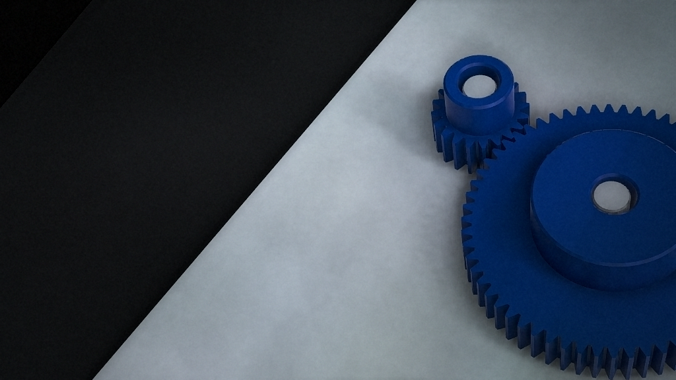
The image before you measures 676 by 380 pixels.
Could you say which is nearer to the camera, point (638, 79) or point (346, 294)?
point (346, 294)

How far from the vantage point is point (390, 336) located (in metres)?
0.237

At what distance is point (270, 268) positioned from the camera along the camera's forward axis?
0.821 feet

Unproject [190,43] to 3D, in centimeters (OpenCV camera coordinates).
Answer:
(-4.0, -4.0, 30.1)

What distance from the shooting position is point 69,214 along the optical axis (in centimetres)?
27.5

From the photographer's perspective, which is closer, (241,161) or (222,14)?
(241,161)

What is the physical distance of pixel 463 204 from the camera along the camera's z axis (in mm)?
240

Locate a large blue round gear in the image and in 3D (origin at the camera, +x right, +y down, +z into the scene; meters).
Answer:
(587, 258), at (0.049, 0.013, 0.217)

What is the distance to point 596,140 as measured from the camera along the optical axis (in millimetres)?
232

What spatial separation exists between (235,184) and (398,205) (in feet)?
0.141

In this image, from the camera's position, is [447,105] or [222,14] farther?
[222,14]

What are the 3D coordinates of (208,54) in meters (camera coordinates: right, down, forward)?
(-0.034, -0.036, 0.298)

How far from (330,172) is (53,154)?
2.96 inches

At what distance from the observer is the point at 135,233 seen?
269mm

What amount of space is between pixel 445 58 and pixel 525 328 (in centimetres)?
8.1

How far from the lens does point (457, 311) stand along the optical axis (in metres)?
0.238

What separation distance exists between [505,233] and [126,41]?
127 millimetres

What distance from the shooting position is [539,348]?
227 millimetres
